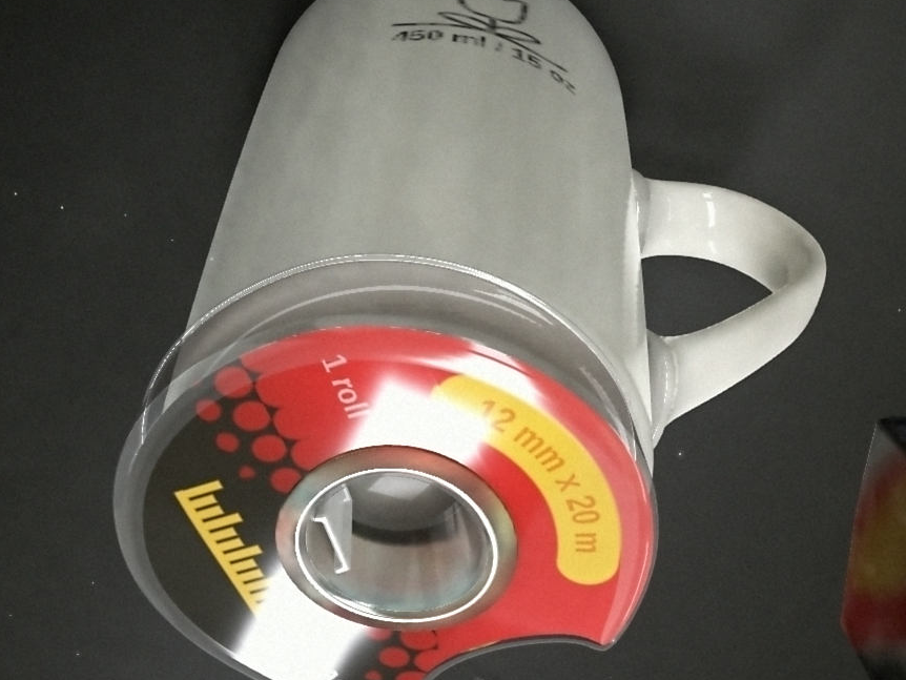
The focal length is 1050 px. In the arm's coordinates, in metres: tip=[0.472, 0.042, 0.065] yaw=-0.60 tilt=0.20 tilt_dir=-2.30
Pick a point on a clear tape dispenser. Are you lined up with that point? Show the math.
Clear tape dispenser: at (238, 539)
Going straight down, the gripper lands at: (389, 367)
Error right in the image ≈ -0.020 m
Error up in the image ≈ -0.027 m
Image right, in the arm's axes = (cos(yaw), sin(yaw)) = (cos(-0.60), sin(-0.60)) = (0.825, -0.565)
Image up, in the arm's axes = (-sin(yaw), cos(yaw)) = (0.565, 0.825)
Move = error right × image right + error up × image up = -0.020 × (0.825, -0.565) + (-0.027) × (0.565, 0.825) = (-0.032, -0.011) m
Goal = tip + move = (0.472, 0.042) + (-0.032, -0.011) = (0.440, 0.031) m
Distance to move = √((-0.032)² + (-0.011)²) = 0.034 m
Lined up (within 0.02 m)? 0.034 ≥ 0.02, so no
